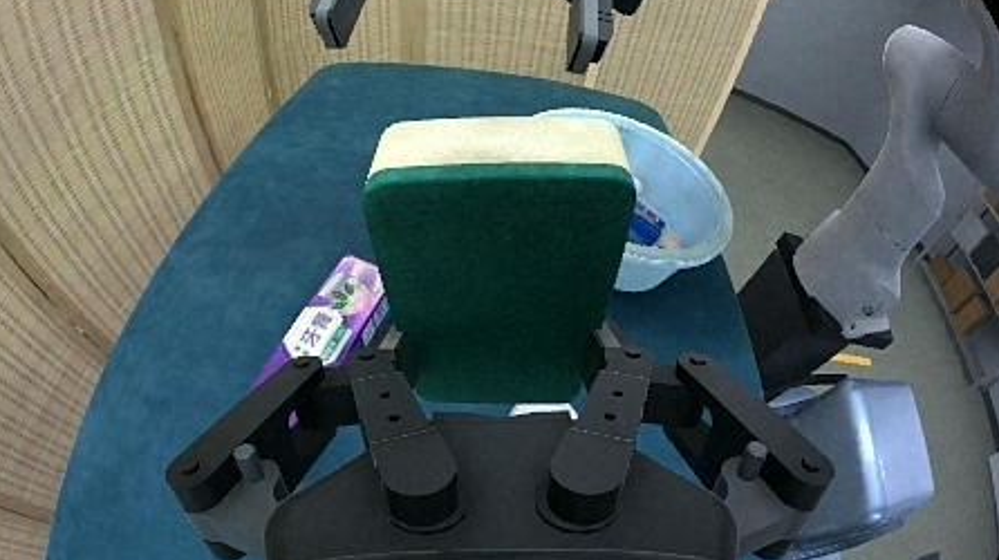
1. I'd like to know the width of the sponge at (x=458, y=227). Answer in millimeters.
Somewhere near 66 mm.
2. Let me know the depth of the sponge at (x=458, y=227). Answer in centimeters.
9.6 cm, roughly.
